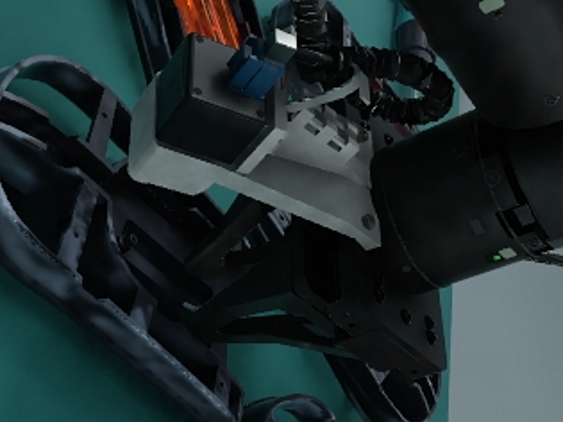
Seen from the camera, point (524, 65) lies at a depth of 29.7 cm.
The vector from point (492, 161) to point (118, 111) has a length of 15.8 cm.
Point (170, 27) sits 49.0 cm from the camera.
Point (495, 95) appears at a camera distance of 31.0 cm.
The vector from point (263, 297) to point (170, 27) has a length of 17.7 cm.
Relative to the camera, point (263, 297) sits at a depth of 36.9 cm.
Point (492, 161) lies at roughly 34.2 cm from the camera.
